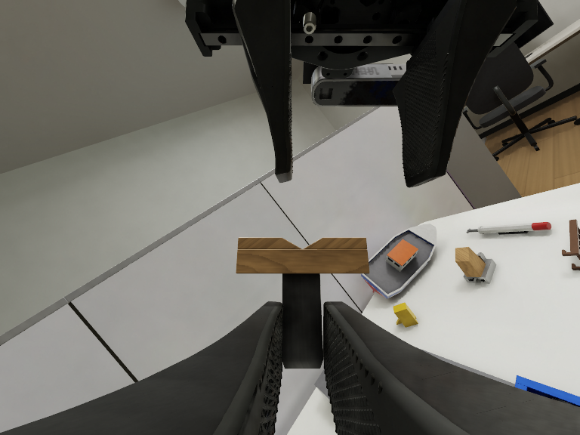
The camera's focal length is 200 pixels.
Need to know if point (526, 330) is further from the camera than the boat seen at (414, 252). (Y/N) N
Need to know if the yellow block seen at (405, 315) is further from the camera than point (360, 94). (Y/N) Y
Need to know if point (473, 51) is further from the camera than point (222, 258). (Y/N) N
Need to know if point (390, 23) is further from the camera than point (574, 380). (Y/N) N
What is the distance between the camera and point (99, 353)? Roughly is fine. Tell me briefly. Close to 0.31 meters.
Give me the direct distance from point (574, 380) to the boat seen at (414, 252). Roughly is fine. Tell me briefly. 0.28 meters
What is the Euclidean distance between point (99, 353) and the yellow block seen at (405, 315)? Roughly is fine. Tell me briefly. roughly 0.52 meters
